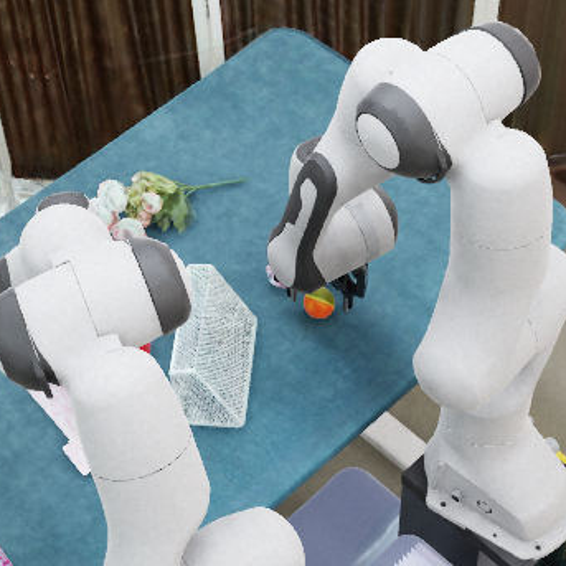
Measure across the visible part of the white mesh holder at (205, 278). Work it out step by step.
True size ≈ 22.2 cm
Opposite edges: (203, 425), (222, 277)
Apparent size = √((222 − 203)² + (425 − 277)²) = 149 px
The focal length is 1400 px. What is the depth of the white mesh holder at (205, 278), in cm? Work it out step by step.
Distance from the camera = focal length × true size ÷ apparent size = 1400 × 22.2 ÷ 149 = 208.6 cm
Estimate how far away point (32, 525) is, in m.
1.955
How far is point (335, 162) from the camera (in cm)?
167.9
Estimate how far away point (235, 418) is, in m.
2.016
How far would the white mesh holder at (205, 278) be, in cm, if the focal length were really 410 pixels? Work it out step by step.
Distance from the camera = focal length × true size ÷ apparent size = 410 × 22.2 ÷ 149 = 61.1 cm
